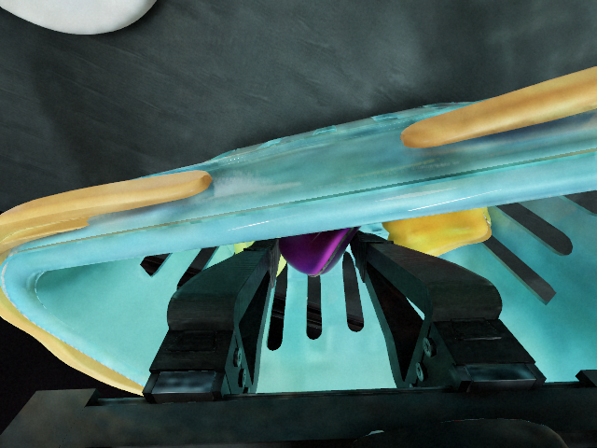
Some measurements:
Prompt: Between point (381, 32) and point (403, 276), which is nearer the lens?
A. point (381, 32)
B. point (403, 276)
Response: B

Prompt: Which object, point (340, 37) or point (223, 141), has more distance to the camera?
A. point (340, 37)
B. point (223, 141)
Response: B

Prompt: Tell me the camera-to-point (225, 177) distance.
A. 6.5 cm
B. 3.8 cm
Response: A

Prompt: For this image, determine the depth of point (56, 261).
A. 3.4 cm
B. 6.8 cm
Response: B

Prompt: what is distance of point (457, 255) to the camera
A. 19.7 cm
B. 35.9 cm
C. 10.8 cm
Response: A

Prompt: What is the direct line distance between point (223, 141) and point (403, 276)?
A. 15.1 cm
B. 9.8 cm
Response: A

